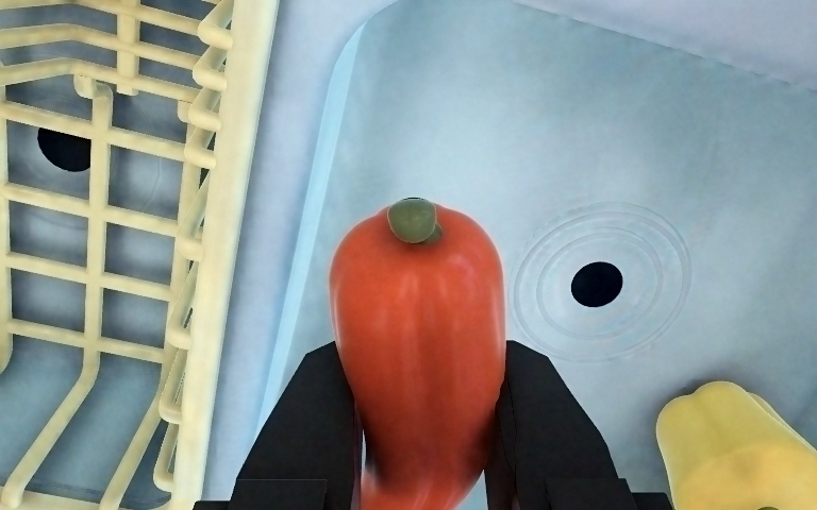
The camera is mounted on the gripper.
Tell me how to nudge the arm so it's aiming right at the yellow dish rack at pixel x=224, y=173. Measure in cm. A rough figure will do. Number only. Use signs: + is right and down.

[-4, -3]

